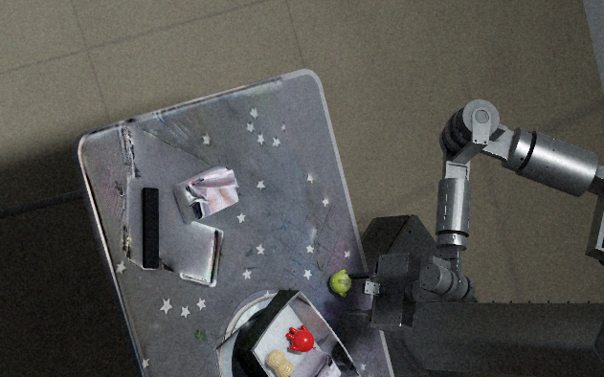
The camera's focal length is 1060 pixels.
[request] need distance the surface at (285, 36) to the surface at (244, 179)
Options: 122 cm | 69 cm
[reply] 122 cm
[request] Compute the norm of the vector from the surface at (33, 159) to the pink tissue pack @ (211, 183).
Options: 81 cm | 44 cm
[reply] 81 cm
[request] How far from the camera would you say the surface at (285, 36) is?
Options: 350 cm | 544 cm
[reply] 350 cm
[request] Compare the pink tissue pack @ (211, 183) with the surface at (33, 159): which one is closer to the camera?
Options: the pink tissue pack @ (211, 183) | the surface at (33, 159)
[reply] the pink tissue pack @ (211, 183)
